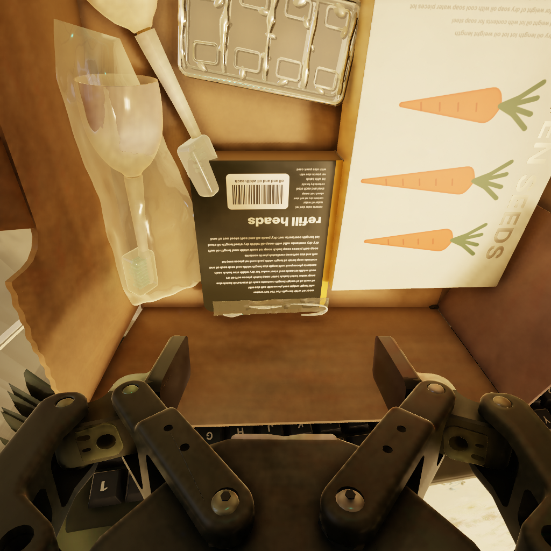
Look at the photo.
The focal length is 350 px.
Give the depth of the point at 354,58 relative to the camera. Report lengths in inches. Leave out the unit.
6.4
Give the depth of the small black carton @ 256,226 relative to the camera. Report lengths in inches. Leave out the unit.
8.0
Give the depth of the point at 536,346 relative to the camera. Report lengths in inches. Leave out the unit.
7.7
